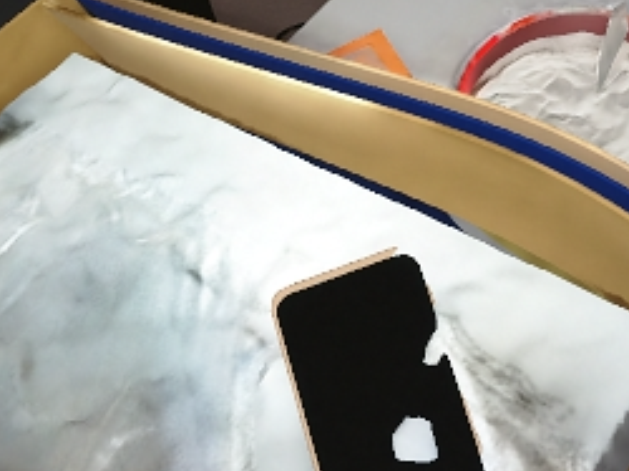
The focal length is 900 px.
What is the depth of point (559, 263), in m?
0.46
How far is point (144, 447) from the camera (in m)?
0.39
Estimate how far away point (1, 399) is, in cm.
41.0
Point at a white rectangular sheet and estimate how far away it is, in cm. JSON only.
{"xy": [91, 311], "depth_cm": 43.2}
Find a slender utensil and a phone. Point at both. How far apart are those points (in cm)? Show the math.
Slender utensil: pixel (617, 16), depth ≈ 64.0 cm
Phone: pixel (335, 381), depth ≈ 39.2 cm
Offset across the image ≈ 27.3 cm
Depth offset = 64.0 − 39.2 = 24.8 cm
Straight-line distance = √(offset across the image² + depth offset²) = √(27.3² + 24.8²) = 36.9 cm
